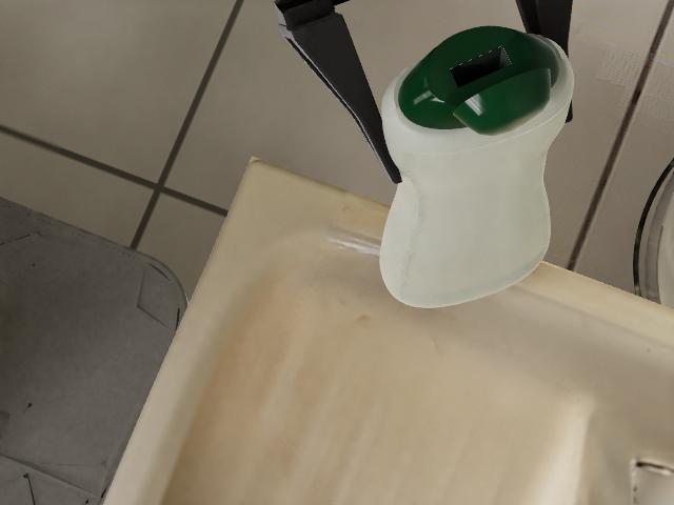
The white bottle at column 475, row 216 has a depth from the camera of thirty-nine inches.
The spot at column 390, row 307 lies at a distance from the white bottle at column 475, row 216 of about eight inches.
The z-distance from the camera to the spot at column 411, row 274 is forty-one inches.
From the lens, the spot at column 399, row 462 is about forty-six inches away.
